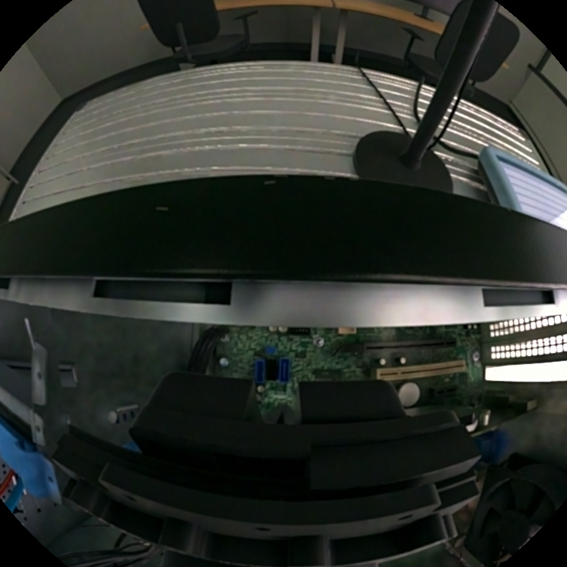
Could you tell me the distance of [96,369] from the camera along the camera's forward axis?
0.241 feet

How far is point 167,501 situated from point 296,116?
373mm

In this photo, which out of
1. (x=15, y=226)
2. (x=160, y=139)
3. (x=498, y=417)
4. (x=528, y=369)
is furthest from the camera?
(x=160, y=139)

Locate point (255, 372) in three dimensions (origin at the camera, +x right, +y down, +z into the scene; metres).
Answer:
(-0.021, 0.064, 0.169)

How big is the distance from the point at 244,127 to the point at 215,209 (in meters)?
0.32

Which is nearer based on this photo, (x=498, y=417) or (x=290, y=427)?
(x=290, y=427)

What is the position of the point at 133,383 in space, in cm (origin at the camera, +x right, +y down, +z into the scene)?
(-7.4, 4.9, 9.8)

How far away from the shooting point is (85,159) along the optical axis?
0.29 metres

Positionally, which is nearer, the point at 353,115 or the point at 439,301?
the point at 439,301

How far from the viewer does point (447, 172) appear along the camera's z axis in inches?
9.39

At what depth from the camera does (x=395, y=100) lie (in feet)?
1.00

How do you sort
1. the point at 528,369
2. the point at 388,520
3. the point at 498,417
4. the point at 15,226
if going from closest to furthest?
the point at 388,520, the point at 15,226, the point at 498,417, the point at 528,369

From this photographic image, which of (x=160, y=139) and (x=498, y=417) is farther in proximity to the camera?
(x=160, y=139)

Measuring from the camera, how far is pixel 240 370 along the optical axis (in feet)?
0.58

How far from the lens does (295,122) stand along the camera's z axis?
0.28 meters

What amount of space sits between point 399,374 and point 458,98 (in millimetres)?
258

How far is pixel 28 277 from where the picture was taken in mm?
39

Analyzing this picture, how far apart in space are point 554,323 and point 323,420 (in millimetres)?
191

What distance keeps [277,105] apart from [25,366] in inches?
16.25

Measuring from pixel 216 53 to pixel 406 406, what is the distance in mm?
1793

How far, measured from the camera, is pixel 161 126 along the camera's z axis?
293mm

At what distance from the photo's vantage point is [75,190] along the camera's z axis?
10.56 inches

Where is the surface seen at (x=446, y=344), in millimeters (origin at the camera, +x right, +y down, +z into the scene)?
(142, 53, 176)
